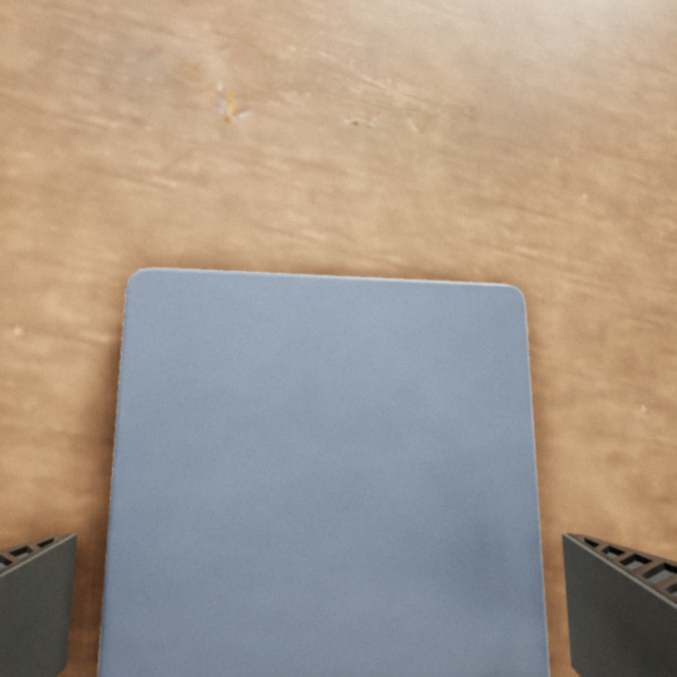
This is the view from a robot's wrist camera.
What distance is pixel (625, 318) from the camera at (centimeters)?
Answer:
13.1
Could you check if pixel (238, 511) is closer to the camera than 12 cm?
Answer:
yes
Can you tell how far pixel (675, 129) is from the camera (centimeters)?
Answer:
14.5
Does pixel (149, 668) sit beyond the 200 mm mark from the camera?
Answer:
no
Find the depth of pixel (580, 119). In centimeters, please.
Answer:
13.9
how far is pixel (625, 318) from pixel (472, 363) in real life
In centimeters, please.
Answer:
6.5
